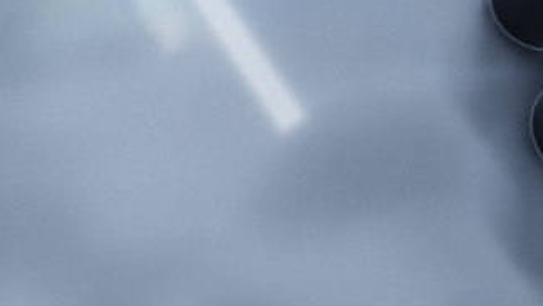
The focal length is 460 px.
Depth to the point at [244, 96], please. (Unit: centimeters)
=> 12.5 cm
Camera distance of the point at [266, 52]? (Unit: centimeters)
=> 12.8 cm
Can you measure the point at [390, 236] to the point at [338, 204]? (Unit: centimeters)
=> 1.5 cm
